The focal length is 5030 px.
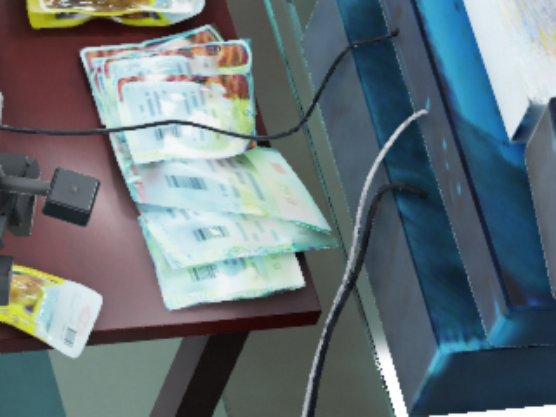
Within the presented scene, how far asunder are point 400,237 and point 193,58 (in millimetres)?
379

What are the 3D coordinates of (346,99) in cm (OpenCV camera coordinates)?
(6.2, -9.8, 454.7)

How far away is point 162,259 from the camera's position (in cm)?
460.3

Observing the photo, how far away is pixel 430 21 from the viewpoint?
14.647ft

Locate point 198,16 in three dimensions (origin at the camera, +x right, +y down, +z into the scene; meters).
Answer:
(-0.075, -0.182, 4.777)

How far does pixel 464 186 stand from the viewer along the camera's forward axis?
438.7cm

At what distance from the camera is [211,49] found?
15.541 feet

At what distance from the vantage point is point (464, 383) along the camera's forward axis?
441.7cm

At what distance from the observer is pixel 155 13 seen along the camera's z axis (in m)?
4.753

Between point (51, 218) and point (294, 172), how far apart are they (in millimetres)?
241

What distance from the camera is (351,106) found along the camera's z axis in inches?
178.56

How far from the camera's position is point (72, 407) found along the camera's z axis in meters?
5.393

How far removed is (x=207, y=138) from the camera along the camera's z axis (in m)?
4.668

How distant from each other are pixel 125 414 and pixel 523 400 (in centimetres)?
84.2

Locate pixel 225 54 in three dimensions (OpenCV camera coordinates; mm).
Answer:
(-50, -145, 4738)
